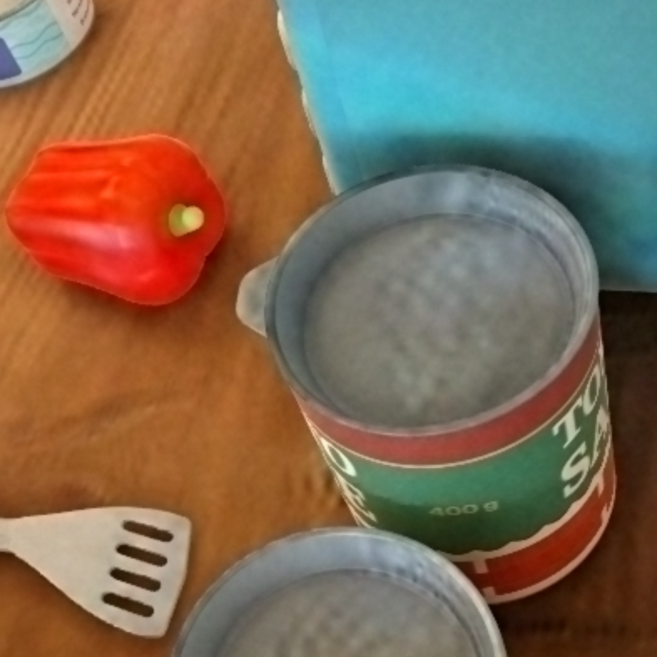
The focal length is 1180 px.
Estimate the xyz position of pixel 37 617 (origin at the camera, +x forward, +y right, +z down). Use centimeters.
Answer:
(31.7, -8.0, 8.0)

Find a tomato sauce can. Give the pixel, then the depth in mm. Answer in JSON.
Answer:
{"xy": [483, 311], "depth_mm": 250}

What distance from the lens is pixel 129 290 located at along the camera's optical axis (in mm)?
358

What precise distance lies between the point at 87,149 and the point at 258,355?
0.085 metres

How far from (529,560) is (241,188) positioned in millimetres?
178

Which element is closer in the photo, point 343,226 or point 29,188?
point 343,226

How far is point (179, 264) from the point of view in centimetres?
35.8

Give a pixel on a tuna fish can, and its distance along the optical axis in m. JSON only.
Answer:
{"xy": [2, 2], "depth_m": 0.458}

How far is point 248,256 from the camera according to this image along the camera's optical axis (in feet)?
1.243

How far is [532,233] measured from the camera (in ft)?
0.848

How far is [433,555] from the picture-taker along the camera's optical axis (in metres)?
0.238

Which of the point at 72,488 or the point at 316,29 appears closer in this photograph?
the point at 316,29

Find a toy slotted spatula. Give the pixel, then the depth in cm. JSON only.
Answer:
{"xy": [79, 567], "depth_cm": 31.2}

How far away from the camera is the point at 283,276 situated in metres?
0.255

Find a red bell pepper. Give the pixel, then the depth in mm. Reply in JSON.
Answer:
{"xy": [99, 236], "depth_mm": 347}

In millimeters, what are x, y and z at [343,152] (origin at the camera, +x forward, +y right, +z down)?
(288, 4, -42)

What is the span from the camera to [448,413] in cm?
23.7

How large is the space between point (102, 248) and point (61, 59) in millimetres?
145

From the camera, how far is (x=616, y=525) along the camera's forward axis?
0.964ft

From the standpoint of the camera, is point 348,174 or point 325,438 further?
point 348,174
